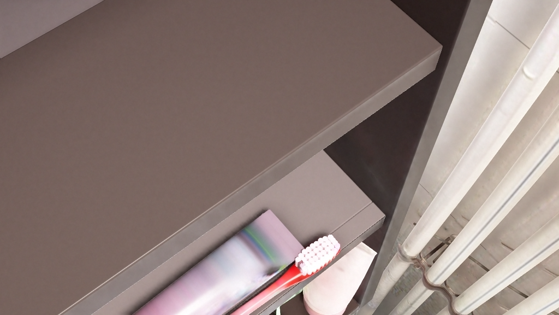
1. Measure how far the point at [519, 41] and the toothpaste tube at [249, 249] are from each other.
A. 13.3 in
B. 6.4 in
A.
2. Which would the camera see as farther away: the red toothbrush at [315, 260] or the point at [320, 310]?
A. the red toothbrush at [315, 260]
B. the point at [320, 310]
B.
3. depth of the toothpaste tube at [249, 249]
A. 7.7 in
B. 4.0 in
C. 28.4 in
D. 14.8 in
D.
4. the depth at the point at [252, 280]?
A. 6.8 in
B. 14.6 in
B.
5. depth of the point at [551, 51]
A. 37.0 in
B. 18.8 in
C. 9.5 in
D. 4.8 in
B.
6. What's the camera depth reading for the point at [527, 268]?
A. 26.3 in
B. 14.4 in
A.
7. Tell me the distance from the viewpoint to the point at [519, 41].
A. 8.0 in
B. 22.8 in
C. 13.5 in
B.
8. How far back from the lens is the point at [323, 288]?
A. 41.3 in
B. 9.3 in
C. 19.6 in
C.
